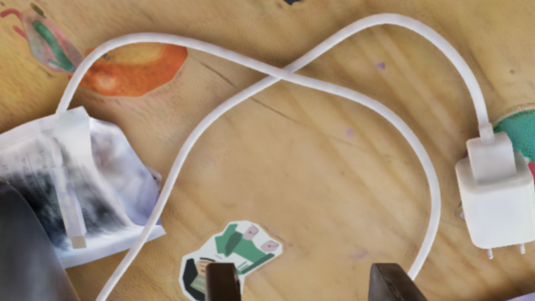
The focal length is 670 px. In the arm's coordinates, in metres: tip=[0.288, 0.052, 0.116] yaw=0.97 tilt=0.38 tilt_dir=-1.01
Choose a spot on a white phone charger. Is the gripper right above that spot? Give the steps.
White phone charger: pixel (497, 180)
Spot straight below the gripper: (301, 79)
Error right in the image ~ 0.079 m
Error up in the image ~ -0.027 m
Image right, in the arm's axes = (cos(yaw), sin(yaw)) = (cos(0.97), sin(0.97)) = (0.565, 0.825)
Image up, in the arm's axes = (-sin(yaw), cos(yaw)) = (-0.825, 0.565)
Move = error right * image right + error up * image up = 0.079 * (0.565, 0.825) + (-0.027) * (-0.825, 0.565) = (0.067, 0.050) m
Target = tip + move = (0.288, 0.052) + (0.067, 0.050) = (0.355, 0.102) m
Length of the move = sqrt(0.067**2 + 0.050**2) = 0.084 m
Lined up (within 0.02 m)? 0.084 >= 0.02, so no
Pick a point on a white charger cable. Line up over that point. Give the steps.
White charger cable: pixel (432, 229)
Spot straight below the gripper: (301, 79)
Error right in the image ~ 0.060 m
Error up in the image ~ -0.054 m
Image right, in the arm's axes = (cos(yaw), sin(yaw)) = (cos(0.97), sin(0.97)) = (0.565, 0.825)
Image up, in the arm's axes = (-sin(yaw), cos(yaw)) = (-0.825, 0.565)
Move = error right * image right + error up * image up = 0.060 * (0.565, 0.825) + (-0.054) * (-0.825, 0.565) = (0.078, 0.019) m
Target = tip + move = (0.288, 0.052) + (0.078, 0.019) = (0.366, 0.071) m
Length of the move = sqrt(0.078**2 + 0.019**2) = 0.080 m
Lined up already (within 0.02 m)? 0.080 >= 0.02, so no
